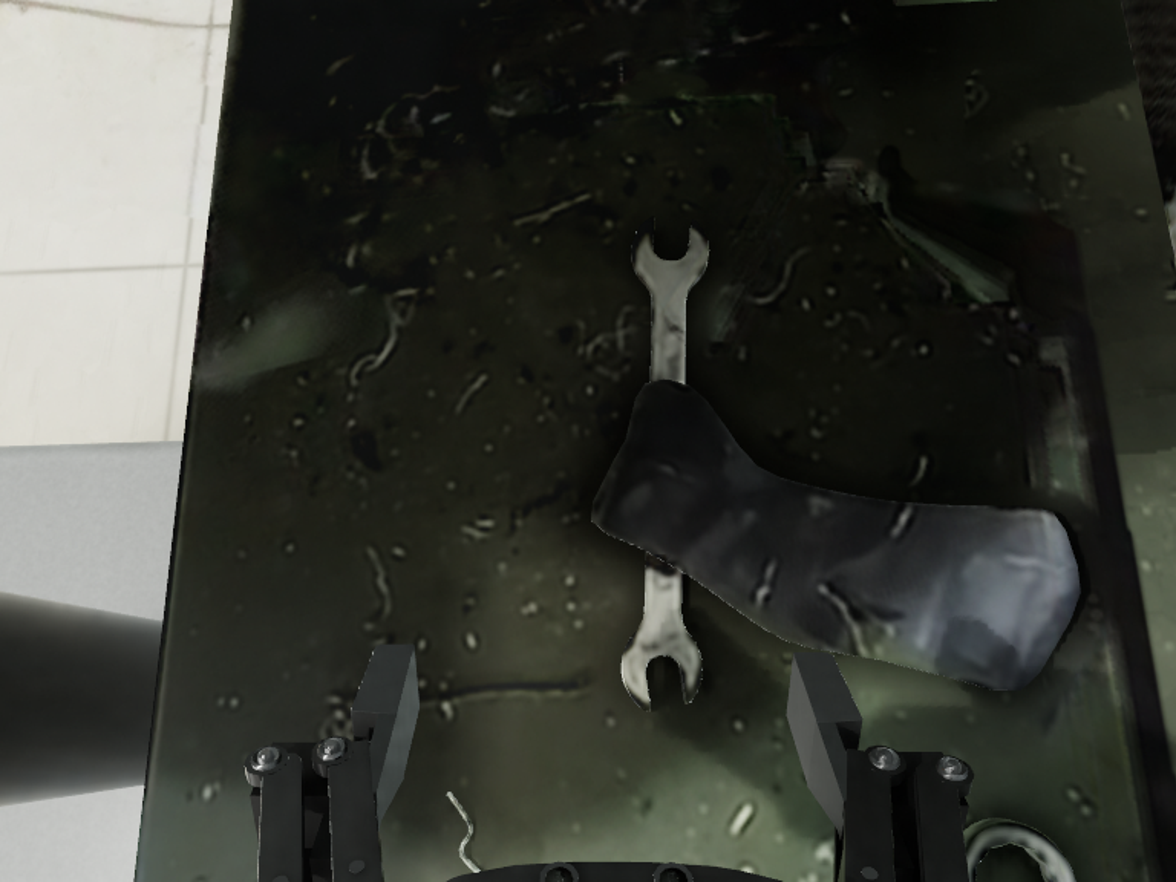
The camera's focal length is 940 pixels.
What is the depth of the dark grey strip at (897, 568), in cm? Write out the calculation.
Actual span: about 13.0 cm
Opposite edges: (609, 468), (1066, 627)
Span in pixels = sqrt((1066 - 609)^2 + (627 - 468)^2) = 484 px
Distance = focal length * actual span / span in pixels = 940 * 13.0 / 484 = 25.2 cm
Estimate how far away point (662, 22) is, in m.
0.33
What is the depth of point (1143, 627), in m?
0.26
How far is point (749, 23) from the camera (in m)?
0.32
